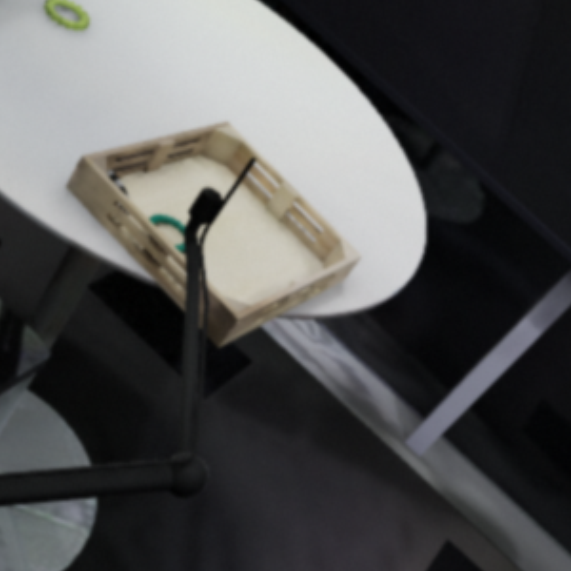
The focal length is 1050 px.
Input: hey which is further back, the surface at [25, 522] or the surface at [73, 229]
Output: The surface at [25, 522].
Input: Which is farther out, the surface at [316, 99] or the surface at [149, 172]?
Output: The surface at [316, 99].
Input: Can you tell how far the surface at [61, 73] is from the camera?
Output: About 150 centimeters.
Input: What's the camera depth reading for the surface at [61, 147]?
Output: About 139 centimeters.
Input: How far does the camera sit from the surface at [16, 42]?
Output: About 150 centimeters.
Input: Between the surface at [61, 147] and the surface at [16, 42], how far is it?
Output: About 21 centimeters.
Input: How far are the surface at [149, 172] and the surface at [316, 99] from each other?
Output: About 51 centimeters.
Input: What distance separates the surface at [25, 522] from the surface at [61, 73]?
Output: About 110 centimeters.
